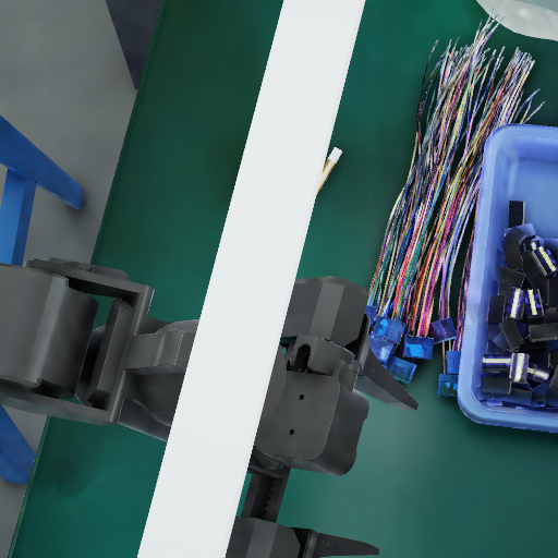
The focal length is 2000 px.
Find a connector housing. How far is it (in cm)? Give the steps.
Pixel: (534, 299)
Edges: (530, 288), (535, 317)
Apparent size = √((535 − 530)² + (317 − 288)²) = 29 px
Physical size ≈ 2.3 cm
Depth = focal length × physical size / apparent size = 2000 × 2.3 / 29 = 158.6 cm
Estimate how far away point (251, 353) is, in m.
0.811
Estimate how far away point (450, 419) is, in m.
1.495
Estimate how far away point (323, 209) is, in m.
1.544
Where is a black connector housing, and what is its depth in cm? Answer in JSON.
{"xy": [516, 392], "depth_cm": 146.9}
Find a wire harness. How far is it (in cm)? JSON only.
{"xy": [411, 348], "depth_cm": 149.3}
